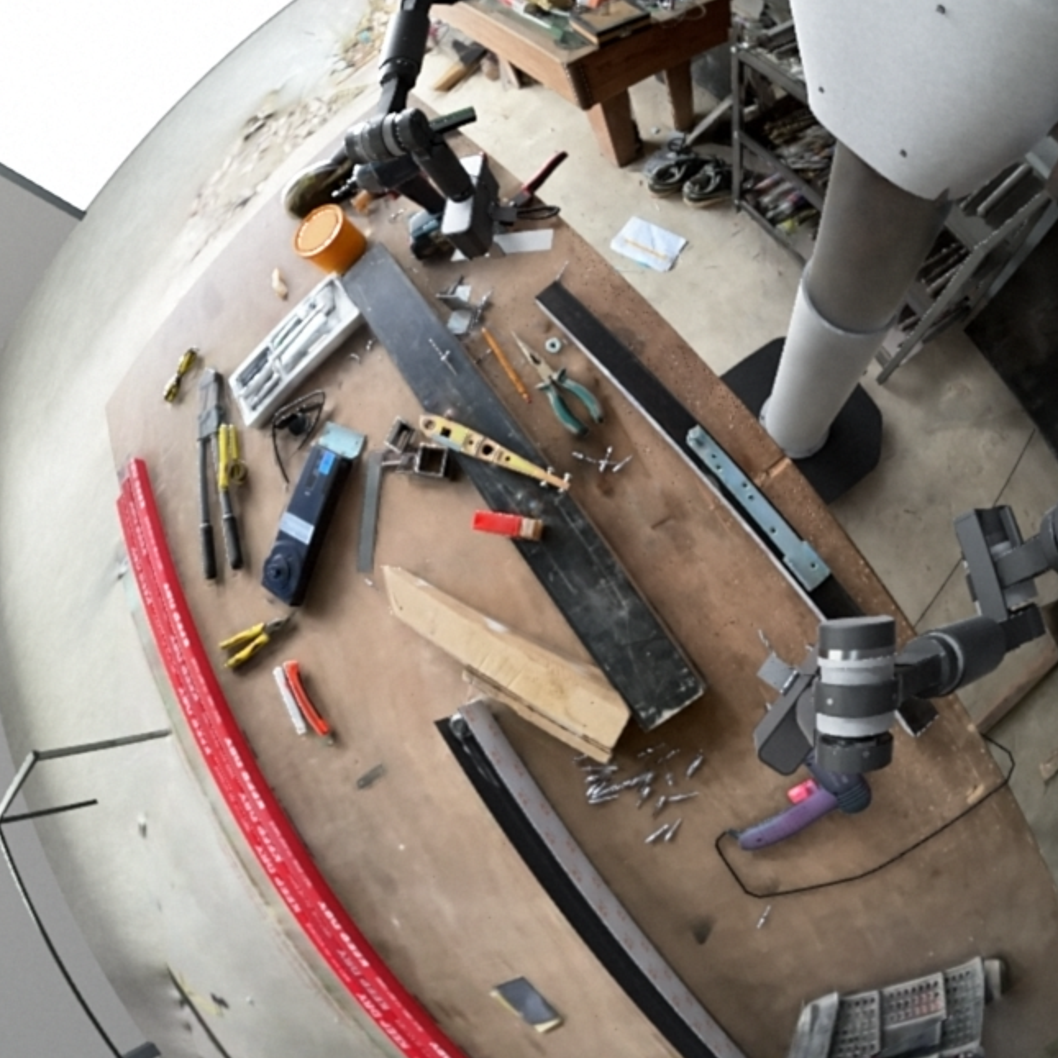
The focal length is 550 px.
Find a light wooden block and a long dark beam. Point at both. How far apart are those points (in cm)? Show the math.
Light wooden block: pixel (589, 722), depth ≈ 70.5 cm
Long dark beam: pixel (622, 617), depth ≈ 72.6 cm
Offset across the image ≈ 14.9 cm
Depth offset = 72.6 - 70.5 = 2.1 cm
Straight-line distance = √(offset across the image² + depth offset²) = √(14.9² + 2.1²) = 15.0 cm
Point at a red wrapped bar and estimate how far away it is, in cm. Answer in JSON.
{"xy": [289, 852], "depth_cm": 82.1}
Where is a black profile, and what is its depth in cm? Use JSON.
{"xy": [611, 921], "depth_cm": 64.7}
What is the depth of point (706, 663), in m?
0.729
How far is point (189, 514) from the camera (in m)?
1.054
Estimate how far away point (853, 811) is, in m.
0.595
